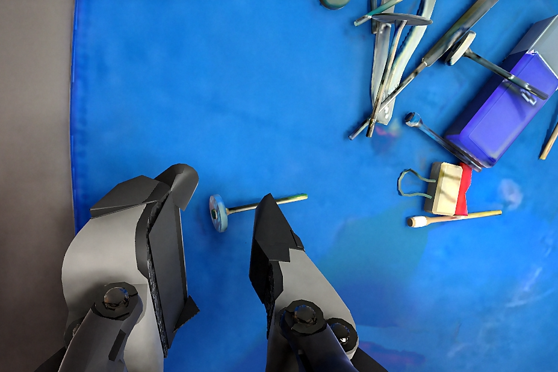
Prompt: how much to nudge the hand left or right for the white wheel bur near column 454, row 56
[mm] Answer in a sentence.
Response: With respect to the gripper tips, the lateral displacement of the white wheel bur near column 454, row 56 is 89 millimeters to the right.

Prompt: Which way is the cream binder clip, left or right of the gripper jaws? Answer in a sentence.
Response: For alignment with the cream binder clip, the direction of travel is right.

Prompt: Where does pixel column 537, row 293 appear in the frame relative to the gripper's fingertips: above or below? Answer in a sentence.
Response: Pixel column 537, row 293 appears below the gripper's fingertips in the frame.

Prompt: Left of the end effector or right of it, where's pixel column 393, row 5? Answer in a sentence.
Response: For alignment with pixel column 393, row 5, the direction of travel is right.

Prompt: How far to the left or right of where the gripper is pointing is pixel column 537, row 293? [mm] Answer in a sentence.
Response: The TCP must translate sideways to align with pixel column 537, row 293, by 156 millimeters to the right.

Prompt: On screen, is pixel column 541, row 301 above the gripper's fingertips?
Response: No.

